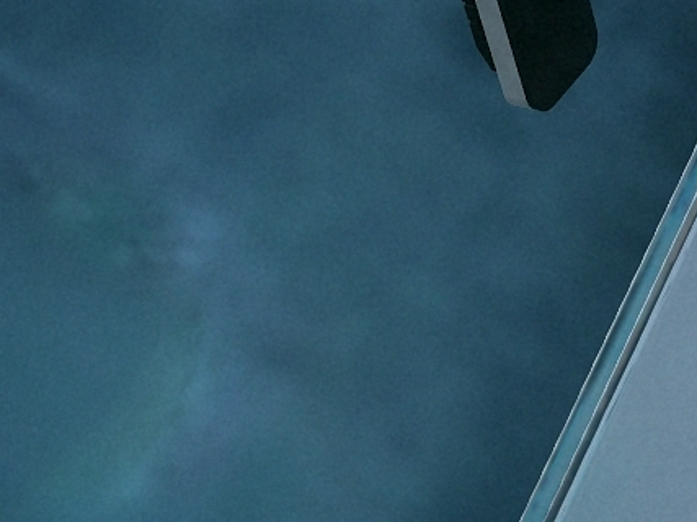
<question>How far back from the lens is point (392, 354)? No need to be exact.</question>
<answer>0.34 meters</answer>
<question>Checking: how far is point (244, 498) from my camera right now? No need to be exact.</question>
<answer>0.33 meters</answer>
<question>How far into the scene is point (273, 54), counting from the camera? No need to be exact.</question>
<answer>0.37 meters</answer>
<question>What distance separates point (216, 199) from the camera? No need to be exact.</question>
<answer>0.36 meters</answer>
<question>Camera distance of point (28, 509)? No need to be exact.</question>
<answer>0.34 meters</answer>
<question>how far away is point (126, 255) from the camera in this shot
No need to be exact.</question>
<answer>0.36 meters</answer>
